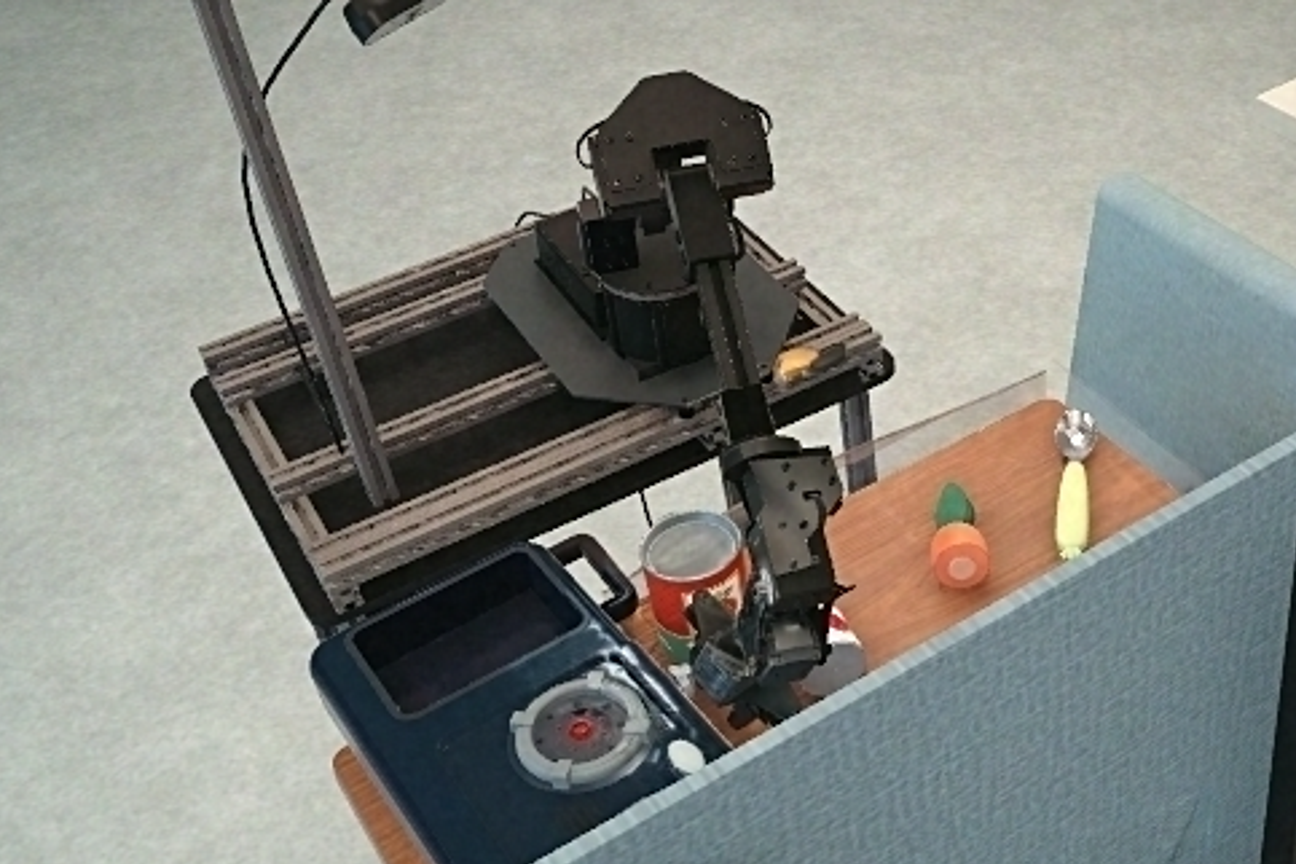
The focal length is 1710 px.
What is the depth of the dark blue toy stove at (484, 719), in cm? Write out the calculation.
Physical size ≈ 17.8 cm
Edge pixels: (373, 782), (628, 638)
Apparent size = √((628 - 373)² + (782 - 638)²) = 293 px
Depth = focal length · physical size / apparent size = 1710 · 17.8 / 293 = 103.9 cm
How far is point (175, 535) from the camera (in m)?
2.361
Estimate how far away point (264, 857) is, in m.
1.918
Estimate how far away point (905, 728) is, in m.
0.701
